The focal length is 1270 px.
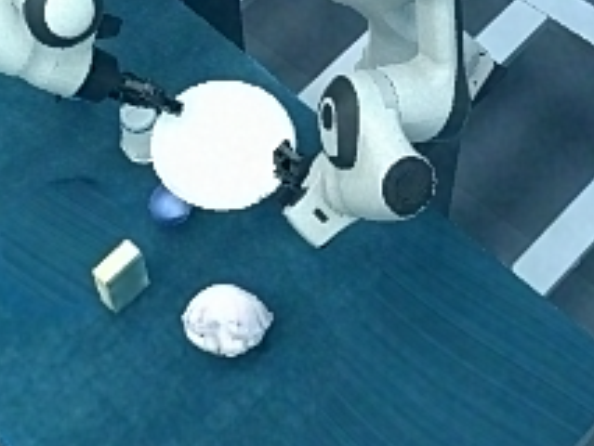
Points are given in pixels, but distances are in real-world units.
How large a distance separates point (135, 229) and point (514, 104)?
4.003ft

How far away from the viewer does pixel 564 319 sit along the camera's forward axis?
1.821 metres

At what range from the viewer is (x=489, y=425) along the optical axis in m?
1.752

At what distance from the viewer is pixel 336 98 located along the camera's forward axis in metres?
1.481

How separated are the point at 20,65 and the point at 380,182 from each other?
519 mm

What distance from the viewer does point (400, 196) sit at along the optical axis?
4.795 feet

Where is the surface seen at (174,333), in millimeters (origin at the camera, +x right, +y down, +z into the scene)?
(-176, 157, 1821)

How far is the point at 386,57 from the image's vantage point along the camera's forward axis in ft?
5.935

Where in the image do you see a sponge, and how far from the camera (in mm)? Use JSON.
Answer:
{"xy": [115, 285], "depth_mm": 1761}

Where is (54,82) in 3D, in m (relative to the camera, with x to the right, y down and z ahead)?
(-0.324, -0.188, 1.677)

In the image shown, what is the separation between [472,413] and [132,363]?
471mm

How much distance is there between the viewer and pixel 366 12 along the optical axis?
1.706 meters

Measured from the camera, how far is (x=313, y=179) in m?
1.576

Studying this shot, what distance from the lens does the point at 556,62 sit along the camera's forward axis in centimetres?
289.8

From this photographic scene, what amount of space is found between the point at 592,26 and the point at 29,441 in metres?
1.536

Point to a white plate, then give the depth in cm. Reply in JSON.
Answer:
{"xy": [238, 118], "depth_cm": 182.9}
